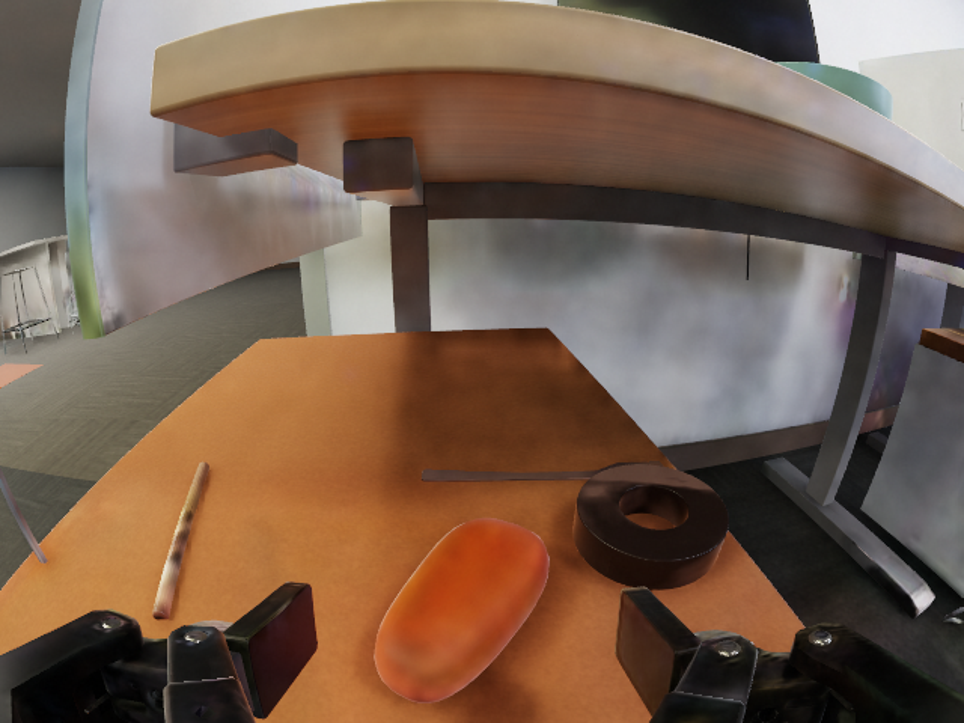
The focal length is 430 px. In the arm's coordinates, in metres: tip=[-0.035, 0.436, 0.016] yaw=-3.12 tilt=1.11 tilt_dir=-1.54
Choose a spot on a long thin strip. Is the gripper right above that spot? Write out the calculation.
Long thin strip: pixel (556, 475)
Spot straight below the gripper: (468, 644)
Gap right in the image ≈ 0.047 m
Gap up in the image ≈ 0.128 m
Image right, in the arm's axes = (cos(yaw), sin(yaw)) = (cos(-3.12), sin(-3.12)) = (-1.000, -0.022)
Image up, in the arm's axes = (-sin(yaw), cos(yaw)) = (0.022, -1.000)
Move = gap right × image right + gap up × image up = 0.047 × (-1.000, -0.022) + 0.128 × (0.022, -1.000) = (-0.044, -0.129) m
Target = tip + move = (-0.035, 0.436) + (-0.044, -0.129) = (-0.079, 0.307) m
Length of the move = √((-0.044)² + (-0.129)²) = 0.136 m
Lined up (within 0.02 m)? 0.136 ≥ 0.02, so no
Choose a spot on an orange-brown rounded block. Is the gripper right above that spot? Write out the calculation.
Orange-brown rounded block: pixel (478, 609)
Spot straight below the gripper: (468, 644)
Gap right in the image ≈ 0.003 m
Gap up in the image ≈ 0.014 m
Image right, in the arm's axes = (cos(yaw), sin(yaw)) = (cos(-3.12), sin(-3.12)) = (-1.000, -0.022)
Image up, in the arm's axes = (-sin(yaw), cos(yaw)) = (0.022, -1.000)
Move = gap right × image right + gap up × image up = 0.003 × (-1.000, -0.022) + 0.014 × (0.022, -1.000) = (-0.003, -0.014) m
Target = tip + move = (-0.035, 0.436) + (-0.003, -0.014) = (-0.038, 0.422) m
Length of the move = √((-0.003)² + (-0.014)²) = 0.014 m
Lined up (within 0.02 m)? 0.014 < 0.02, so yes
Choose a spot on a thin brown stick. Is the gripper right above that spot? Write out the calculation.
Thin brown stick: pixel (158, 607)
Spot straight below the gripper: (468, 644)
Gap right in the image ≈ -0.133 m
Gap up in the image ≈ 0.004 m
Image right, in the arm's axes = (cos(yaw), sin(yaw)) = (cos(-3.12), sin(-3.12)) = (-1.000, -0.022)
Image up, in the arm's axes = (-sin(yaw), cos(yaw)) = (0.022, -1.000)
Move = gap right × image right + gap up × image up = -0.133 × (-1.000, -0.022) + 0.004 × (0.022, -1.000) = (0.133, -0.001) m
Target = tip + move = (-0.035, 0.436) + (0.133, -0.001) = (0.098, 0.435) m
Length of the move = √(0.133² + (-0.001)²) = 0.133 m
Lined up (within 0.02 m)? 0.133 ≥ 0.02, so no
